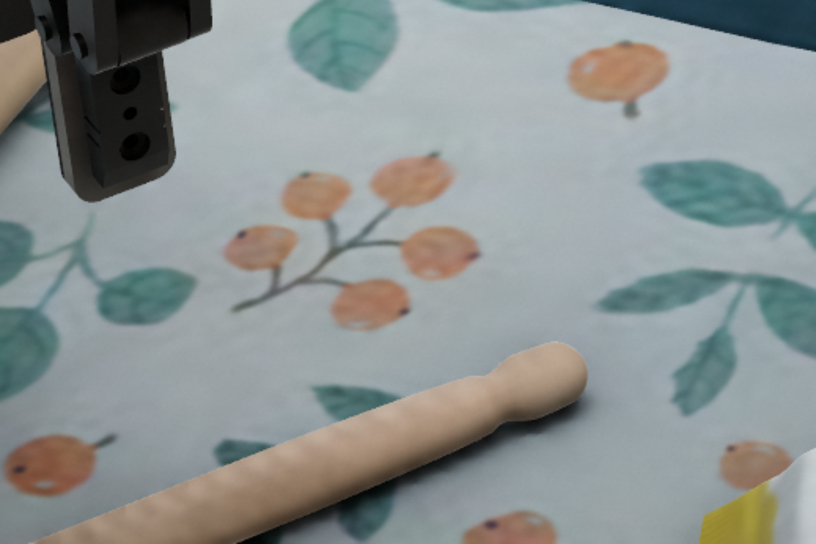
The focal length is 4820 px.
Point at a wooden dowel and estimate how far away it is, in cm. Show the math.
Position in the image: (161, 516)
Opposite edges: (301, 435), (328, 505)
Span in the image = √((328 − 301)² + (505 − 435)²) = 75 px
Real span ≈ 1.6 cm
Depth = focal length × real span / span in the image = 4820 × 1.6 / 75 = 102.8 cm
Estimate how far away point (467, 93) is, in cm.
118.1
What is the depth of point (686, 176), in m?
1.144
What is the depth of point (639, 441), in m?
1.068
